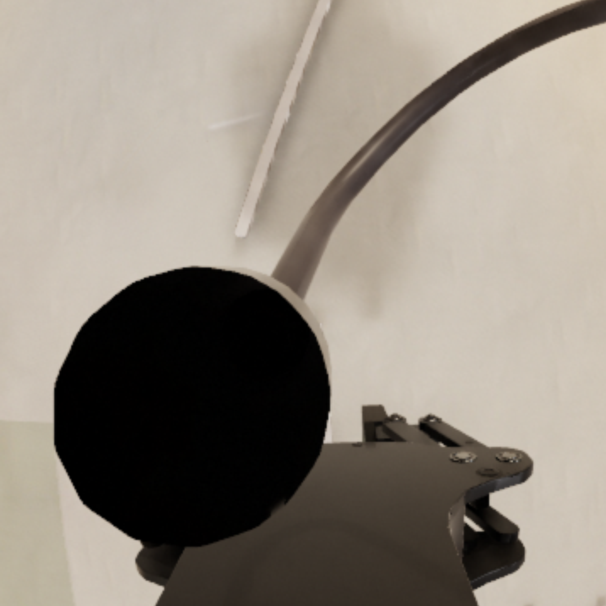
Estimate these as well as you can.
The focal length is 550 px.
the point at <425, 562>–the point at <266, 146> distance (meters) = 0.186
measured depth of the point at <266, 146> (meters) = 0.223
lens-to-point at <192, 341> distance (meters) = 0.029
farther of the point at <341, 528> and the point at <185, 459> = point at <341, 528>
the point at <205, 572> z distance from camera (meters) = 0.071
